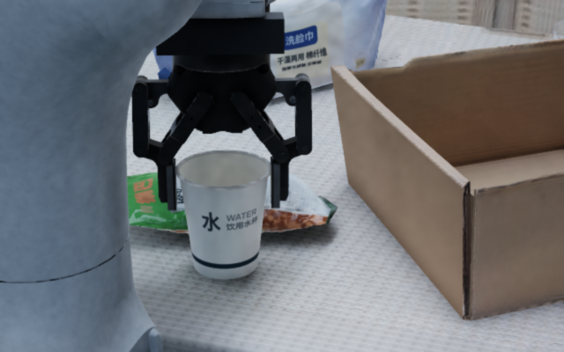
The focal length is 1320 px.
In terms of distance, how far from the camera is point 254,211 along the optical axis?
3.372 ft

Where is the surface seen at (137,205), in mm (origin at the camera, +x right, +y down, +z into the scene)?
(-120, 25, 1103)

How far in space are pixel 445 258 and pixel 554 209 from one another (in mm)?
90

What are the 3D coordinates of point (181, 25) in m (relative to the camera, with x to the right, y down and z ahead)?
(-0.050, -0.076, 0.660)

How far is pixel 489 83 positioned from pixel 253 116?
0.296 m

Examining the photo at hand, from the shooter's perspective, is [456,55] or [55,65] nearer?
[55,65]

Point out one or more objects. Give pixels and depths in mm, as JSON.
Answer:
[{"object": "white paper cup", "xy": [224, 214], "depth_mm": 1017}]

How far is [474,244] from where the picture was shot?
3.171 ft

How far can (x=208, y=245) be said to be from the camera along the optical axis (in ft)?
3.393

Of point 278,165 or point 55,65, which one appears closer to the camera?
point 55,65

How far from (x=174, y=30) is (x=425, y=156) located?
38.7 cm

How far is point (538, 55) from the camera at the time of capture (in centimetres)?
122.5

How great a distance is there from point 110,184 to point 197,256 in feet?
1.030

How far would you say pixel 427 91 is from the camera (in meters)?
1.196

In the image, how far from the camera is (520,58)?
122.0 centimetres

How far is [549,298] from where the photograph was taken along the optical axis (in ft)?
3.319

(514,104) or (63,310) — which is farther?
(514,104)

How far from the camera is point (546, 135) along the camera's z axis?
4.102 ft
